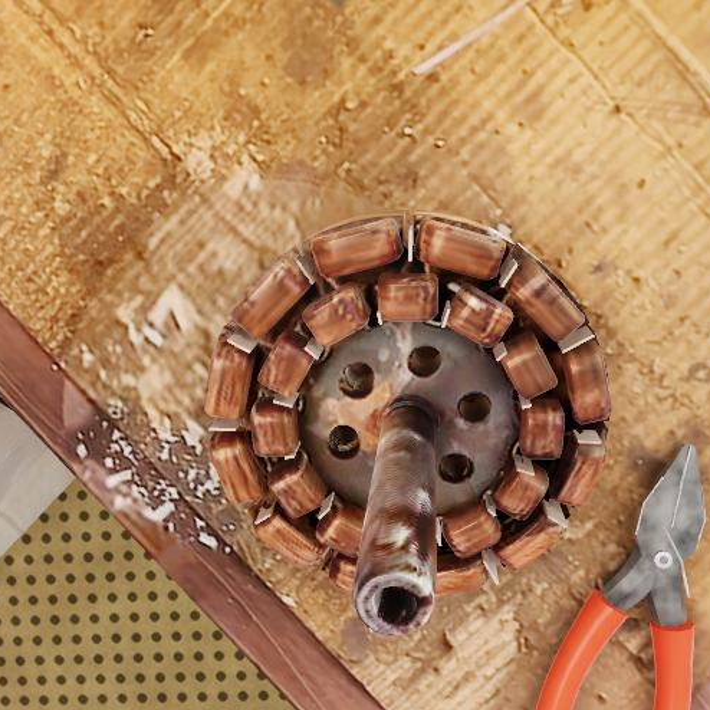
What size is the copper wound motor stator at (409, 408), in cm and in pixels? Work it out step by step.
Real span ≈ 12.6 cm
Edge pixels: (287, 250), (528, 563)
Apparent span = √((528 - 287)² + (563 - 250)²) = 395 px
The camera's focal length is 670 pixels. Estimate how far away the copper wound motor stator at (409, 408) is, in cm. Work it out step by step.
Distance from the camera = focal length × real span / apparent span = 670 × 12.6 / 395 = 21.4 cm
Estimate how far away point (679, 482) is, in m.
0.244
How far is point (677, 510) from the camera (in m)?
0.243
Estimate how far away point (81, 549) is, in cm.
74.5
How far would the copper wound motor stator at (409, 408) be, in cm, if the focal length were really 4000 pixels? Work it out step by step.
Distance from the camera = focal length × real span / apparent span = 4000 × 12.6 / 395 = 127.6 cm
